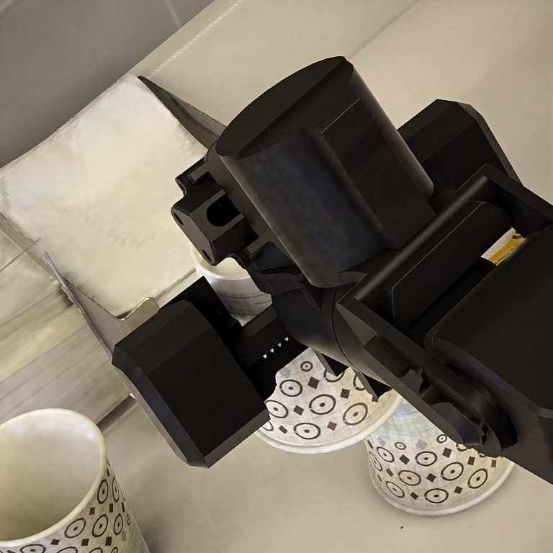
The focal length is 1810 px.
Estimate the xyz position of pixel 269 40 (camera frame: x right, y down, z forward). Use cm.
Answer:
(-0.5, -16.0, 123.0)

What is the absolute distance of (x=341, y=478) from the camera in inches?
40.92

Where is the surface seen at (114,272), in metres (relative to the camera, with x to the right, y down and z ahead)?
(-0.096, -0.002, 1.072)

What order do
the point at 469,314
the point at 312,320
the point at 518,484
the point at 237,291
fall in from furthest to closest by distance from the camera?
the point at 518,484, the point at 237,291, the point at 312,320, the point at 469,314

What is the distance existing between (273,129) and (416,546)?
0.424m

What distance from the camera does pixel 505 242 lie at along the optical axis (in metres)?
1.120

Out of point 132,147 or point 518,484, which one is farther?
point 132,147

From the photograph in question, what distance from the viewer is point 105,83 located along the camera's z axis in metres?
1.175

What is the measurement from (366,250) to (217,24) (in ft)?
1.945

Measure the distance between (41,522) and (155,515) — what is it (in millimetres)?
72

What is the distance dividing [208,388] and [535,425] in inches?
7.63

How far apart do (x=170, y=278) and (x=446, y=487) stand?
0.207 metres

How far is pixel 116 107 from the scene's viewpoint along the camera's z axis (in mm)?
1136

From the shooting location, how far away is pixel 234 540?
3.395 feet

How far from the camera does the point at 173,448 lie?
0.752 m

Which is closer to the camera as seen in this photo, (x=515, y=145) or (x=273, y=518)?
(x=273, y=518)

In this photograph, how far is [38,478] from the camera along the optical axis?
1018mm

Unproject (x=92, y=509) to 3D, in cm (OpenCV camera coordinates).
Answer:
(-9.6, 12.2, 94.7)

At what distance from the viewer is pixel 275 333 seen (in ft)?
2.446

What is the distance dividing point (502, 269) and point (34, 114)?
602 millimetres

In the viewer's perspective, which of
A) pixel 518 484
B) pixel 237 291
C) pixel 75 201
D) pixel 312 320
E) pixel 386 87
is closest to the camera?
pixel 312 320

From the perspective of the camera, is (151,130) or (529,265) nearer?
(529,265)

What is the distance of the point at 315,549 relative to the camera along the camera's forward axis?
1012 mm
